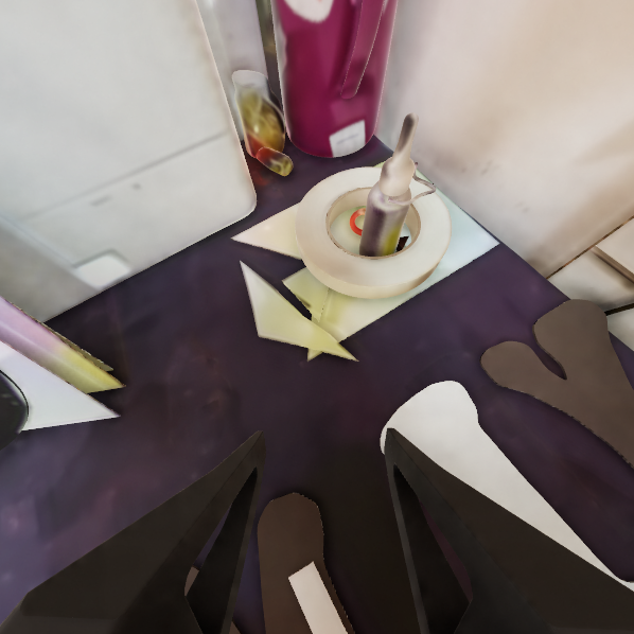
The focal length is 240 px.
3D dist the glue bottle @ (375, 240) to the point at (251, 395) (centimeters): 16.0
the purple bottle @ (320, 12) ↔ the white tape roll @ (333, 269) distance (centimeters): 18.7
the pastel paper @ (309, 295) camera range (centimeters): 22.3
